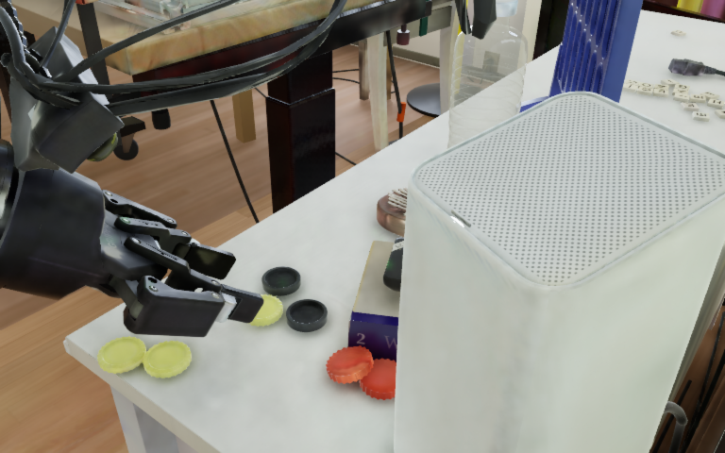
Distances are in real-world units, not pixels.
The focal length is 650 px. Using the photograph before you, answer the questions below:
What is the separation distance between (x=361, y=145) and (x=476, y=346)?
1941mm

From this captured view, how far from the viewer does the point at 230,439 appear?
0.405 m

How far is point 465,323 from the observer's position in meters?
0.269

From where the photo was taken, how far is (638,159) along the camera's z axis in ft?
0.880

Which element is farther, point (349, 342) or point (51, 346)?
point (51, 346)

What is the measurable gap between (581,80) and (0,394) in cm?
118.5

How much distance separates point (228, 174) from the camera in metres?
2.005

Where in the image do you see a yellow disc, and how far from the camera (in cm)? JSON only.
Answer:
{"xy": [172, 355], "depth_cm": 45.9}

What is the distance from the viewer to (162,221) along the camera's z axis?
0.479 m

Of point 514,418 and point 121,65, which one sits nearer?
point 514,418

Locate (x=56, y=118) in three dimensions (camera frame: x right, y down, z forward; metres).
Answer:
(-0.146, -0.051, 0.311)

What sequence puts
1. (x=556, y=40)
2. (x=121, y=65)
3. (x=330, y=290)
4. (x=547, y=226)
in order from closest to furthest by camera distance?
(x=547, y=226), (x=330, y=290), (x=121, y=65), (x=556, y=40)

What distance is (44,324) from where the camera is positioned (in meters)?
1.420

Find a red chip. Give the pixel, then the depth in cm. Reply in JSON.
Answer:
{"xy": [359, 359], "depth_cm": 44.7}

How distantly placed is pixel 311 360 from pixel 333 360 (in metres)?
0.020

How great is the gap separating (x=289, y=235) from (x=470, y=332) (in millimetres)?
350

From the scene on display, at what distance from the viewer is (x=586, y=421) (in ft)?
0.892

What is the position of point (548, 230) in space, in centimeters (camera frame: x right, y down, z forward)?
(7.1, 0.2, 24.8)

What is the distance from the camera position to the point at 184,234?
1.556 feet
